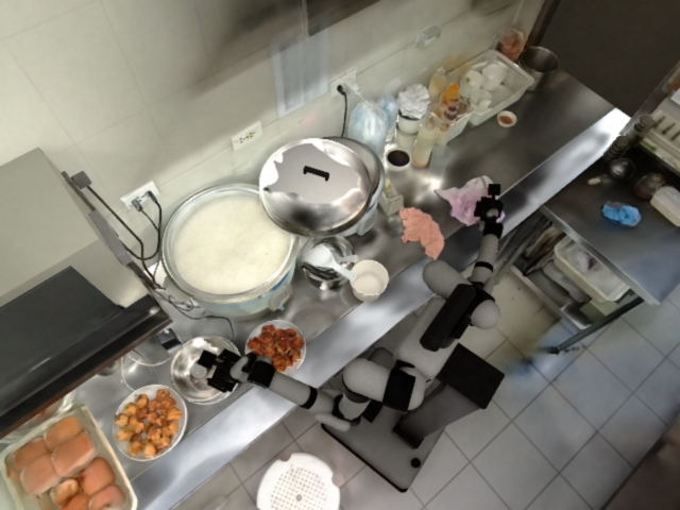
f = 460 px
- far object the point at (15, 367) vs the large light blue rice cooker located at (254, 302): the large light blue rice cooker located at (254, 302)
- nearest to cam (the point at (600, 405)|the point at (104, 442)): the point at (104, 442)
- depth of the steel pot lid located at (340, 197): 5.1 ft
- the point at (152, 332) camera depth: 4.1 ft
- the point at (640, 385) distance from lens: 7.9 ft
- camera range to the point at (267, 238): 5.2 ft
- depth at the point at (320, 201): 5.1 ft
